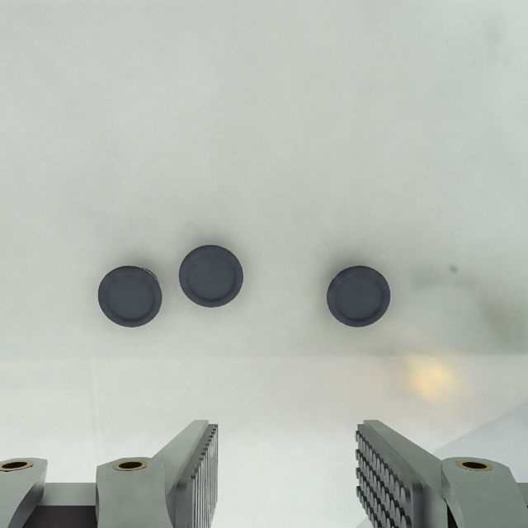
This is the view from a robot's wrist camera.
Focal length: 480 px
What's the spacing between the jaw tips and the black knob at (x=346, y=298)? No need to be exact. Tell me briefly.
7 centimeters from the fingertips.
How far must the end effector move forward until its tips are level with the point at (x=151, y=294)? No need to be exact. Tell me briefly.
4 centimeters forward.
How far does the point at (x=151, y=294) sit to either side of the jaws? No need to be exact. Tell me briefly.
Just about 5 centimeters left.
Q: in the gripper's frame, how should the end effector translate to align with the point at (x=106, y=300)? No need to be exact. Answer in a sentence.
Move 7 centimeters left and 5 centimeters up to align with the point at (x=106, y=300).
